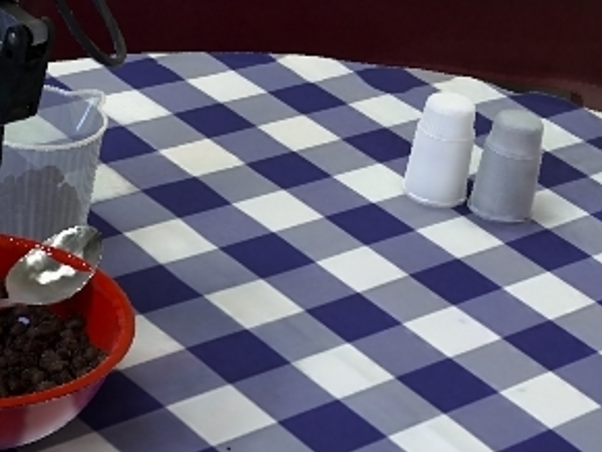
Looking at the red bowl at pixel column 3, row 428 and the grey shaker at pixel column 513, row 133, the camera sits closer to the red bowl.
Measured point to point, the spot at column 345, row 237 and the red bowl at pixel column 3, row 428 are 34.4 centimeters apart.
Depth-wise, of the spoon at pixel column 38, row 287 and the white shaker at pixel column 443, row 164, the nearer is the spoon.
